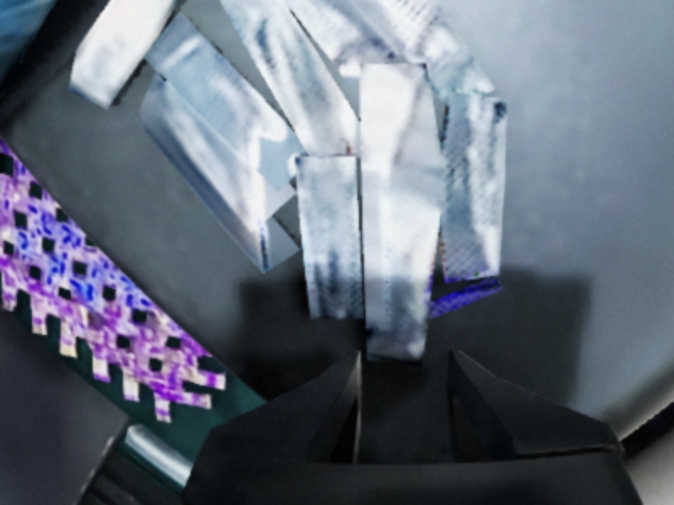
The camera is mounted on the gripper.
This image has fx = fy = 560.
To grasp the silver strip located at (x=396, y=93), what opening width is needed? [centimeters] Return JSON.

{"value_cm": 2.1}

